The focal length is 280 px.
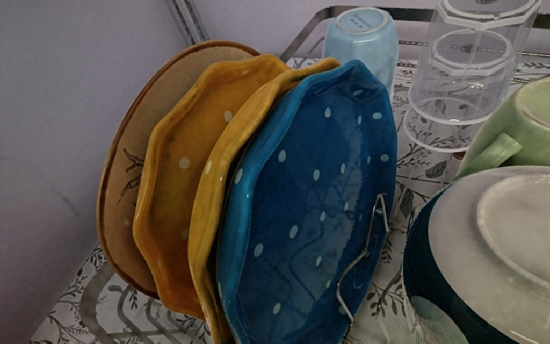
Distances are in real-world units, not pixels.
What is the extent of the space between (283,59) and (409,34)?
0.234m

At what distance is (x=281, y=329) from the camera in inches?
6.79

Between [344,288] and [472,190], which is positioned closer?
[472,190]

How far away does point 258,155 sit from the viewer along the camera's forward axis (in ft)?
0.361

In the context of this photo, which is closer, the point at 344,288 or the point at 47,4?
the point at 344,288

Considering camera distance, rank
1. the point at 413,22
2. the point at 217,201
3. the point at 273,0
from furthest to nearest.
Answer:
the point at 273,0
the point at 413,22
the point at 217,201

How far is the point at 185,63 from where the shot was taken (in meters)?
0.171

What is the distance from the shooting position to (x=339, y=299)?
18.4 centimetres

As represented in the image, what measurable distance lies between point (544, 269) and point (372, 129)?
143mm

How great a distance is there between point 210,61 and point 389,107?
0.134 metres

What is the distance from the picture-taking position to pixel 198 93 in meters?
0.156

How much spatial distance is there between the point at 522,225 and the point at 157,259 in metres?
0.172

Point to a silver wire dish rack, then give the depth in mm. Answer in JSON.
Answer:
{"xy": [100, 336], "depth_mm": 174}

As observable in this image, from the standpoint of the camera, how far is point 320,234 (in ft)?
0.624

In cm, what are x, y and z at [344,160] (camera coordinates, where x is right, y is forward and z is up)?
(5.0, 20.0, 0.8)

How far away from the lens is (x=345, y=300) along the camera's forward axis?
23.2 centimetres

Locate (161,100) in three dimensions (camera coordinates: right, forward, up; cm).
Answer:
(-6.9, 17.0, 4.4)

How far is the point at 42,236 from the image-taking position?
0.353 meters
